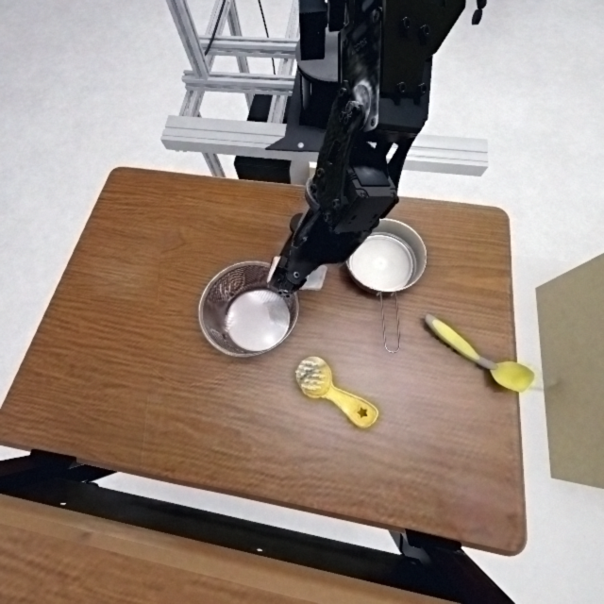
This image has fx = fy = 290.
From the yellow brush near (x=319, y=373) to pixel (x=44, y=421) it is 33.1 centimeters.
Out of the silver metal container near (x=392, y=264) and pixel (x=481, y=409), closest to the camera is pixel (x=481, y=409).
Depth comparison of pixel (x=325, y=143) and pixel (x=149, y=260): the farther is pixel (x=149, y=260).
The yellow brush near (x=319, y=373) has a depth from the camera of 34.1 centimeters.
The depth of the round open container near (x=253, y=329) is 36.8 centimeters.
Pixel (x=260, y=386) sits 34.8 centimeters from the camera.
